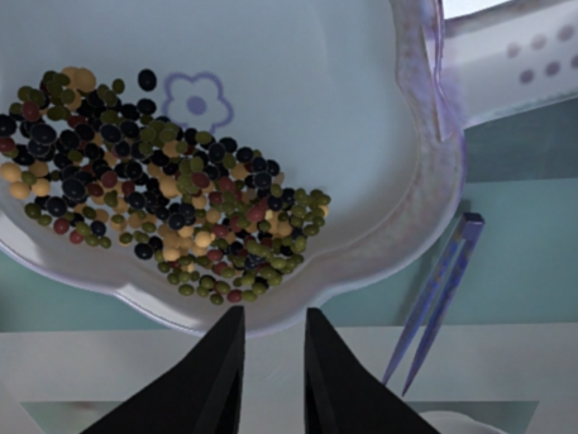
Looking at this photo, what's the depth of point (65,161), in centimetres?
15.7
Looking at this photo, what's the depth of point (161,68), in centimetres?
14.7
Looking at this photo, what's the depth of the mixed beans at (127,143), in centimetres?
14.0
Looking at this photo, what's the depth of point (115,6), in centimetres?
13.7
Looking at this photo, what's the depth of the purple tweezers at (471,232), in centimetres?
17.2
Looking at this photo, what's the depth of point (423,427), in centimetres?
6.0
